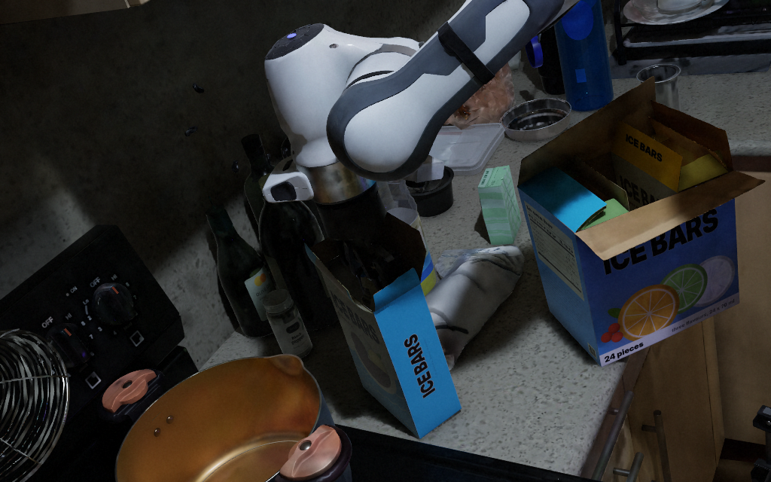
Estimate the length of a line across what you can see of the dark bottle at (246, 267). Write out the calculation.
Actual span ≈ 7.0 cm
Endpoints: (220, 280), (262, 260)
Span in the image = sqrt((262 - 220)^2 + (280 - 260)^2) = 47 px
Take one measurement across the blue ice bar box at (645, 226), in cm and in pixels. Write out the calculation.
Actual span ≈ 30.1 cm
Endpoints: (579, 122), (704, 319)
Span in the image = sqrt((704 - 579)^2 + (319 - 122)^2) = 233 px
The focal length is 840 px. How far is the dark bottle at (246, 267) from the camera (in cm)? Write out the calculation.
Distance from the camera = focal length * actual span / span in the image = 840 * 7.0 / 47 = 125.1 cm
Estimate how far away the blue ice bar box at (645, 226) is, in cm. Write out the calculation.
Distance from the camera = focal length * actual span / span in the image = 840 * 30.1 / 233 = 108.5 cm
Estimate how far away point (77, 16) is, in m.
1.07
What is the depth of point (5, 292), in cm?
100.8
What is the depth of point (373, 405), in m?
1.12
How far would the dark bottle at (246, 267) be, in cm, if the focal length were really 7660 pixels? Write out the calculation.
Distance from the camera = focal length * actual span / span in the image = 7660 * 7.0 / 47 = 1140.9 cm
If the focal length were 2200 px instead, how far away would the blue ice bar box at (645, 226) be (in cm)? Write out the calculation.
Distance from the camera = focal length * actual span / span in the image = 2200 * 30.1 / 233 = 284.2 cm
